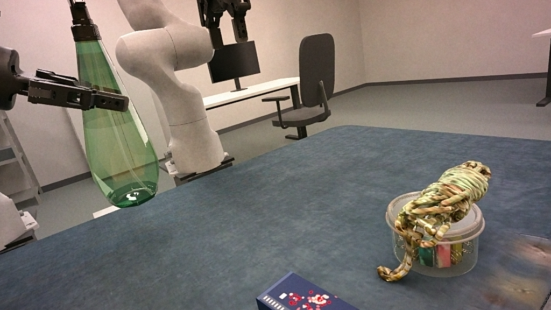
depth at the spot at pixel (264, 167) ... 78.6 centimeters
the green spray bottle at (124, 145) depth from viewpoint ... 41.9 centimeters
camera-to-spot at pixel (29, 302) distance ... 43.2 centimeters
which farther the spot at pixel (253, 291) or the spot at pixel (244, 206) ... the spot at pixel (244, 206)
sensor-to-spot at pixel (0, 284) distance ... 49.3 centimeters
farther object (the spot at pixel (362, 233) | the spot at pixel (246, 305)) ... the spot at pixel (362, 233)
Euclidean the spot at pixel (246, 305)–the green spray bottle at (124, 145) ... 26.7 centimeters
